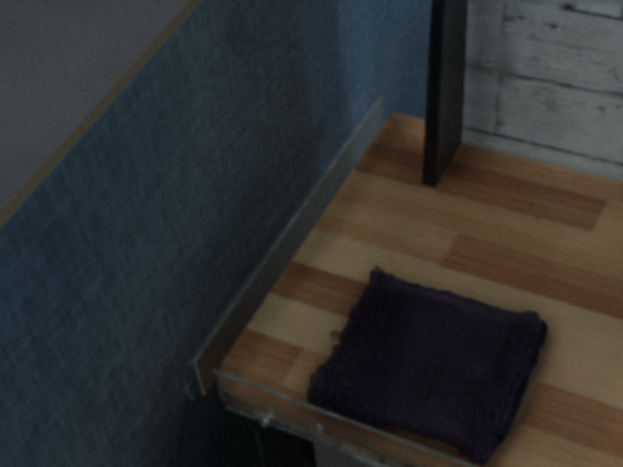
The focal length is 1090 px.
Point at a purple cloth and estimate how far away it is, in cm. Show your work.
Position in the image: (372, 374)
Opposite edges: (343, 330), (523, 394)
Span in the image = √((523 - 343)² + (394 - 330)²) = 191 px
True span ≈ 10.7 cm
Depth = focal length · true span / span in the image = 1090 · 10.7 / 191 = 61.1 cm
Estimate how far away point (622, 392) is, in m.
0.595
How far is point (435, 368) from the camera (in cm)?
61.0
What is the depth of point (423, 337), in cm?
62.5
